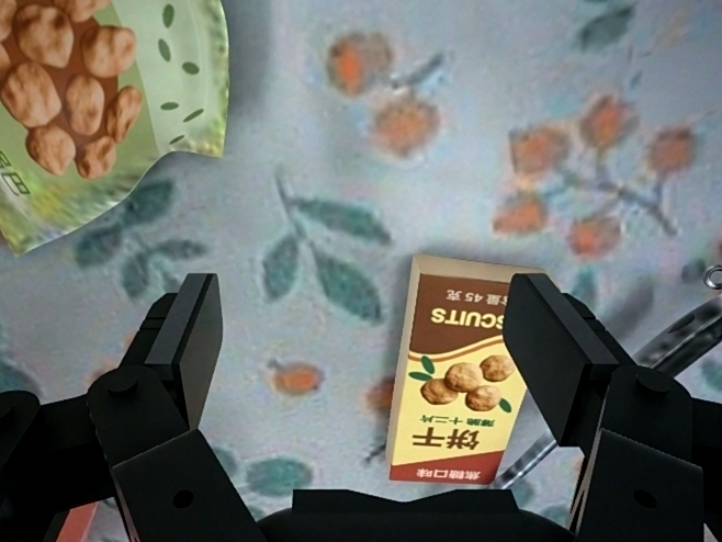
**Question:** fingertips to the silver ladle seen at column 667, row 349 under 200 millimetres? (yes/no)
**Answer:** Yes

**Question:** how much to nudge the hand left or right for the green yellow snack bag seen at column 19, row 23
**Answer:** Left: 97 millimetres

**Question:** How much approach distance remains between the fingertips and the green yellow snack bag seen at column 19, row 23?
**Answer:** 42 millimetres

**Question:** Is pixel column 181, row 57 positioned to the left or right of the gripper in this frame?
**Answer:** Left

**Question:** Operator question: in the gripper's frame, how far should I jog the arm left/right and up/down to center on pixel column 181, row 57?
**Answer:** Left: 53 millimetres and up: 56 millimetres

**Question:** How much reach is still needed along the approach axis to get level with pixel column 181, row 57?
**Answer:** 46 millimetres

